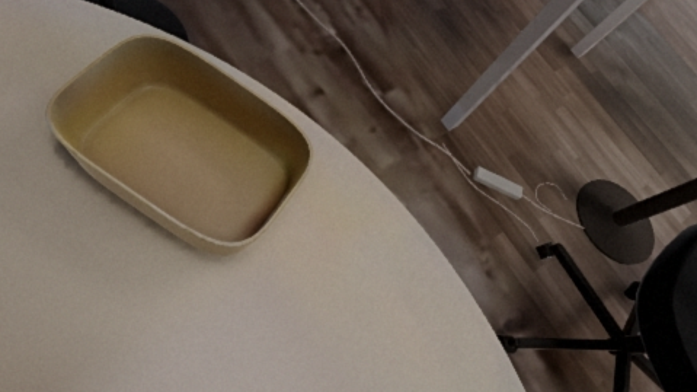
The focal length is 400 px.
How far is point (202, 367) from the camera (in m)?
0.27
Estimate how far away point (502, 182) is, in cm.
137.9
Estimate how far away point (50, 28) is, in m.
0.34
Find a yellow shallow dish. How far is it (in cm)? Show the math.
Location: (146, 130)
Endpoints: (131, 205), (224, 71)
Size in pixels = sqrt((224 - 131)^2 + (205 - 71)^2) = 163 px
Physical size: about 12.3 cm
Depth = focal length * physical size / size in pixels = 400 * 12.3 / 163 = 30.2 cm
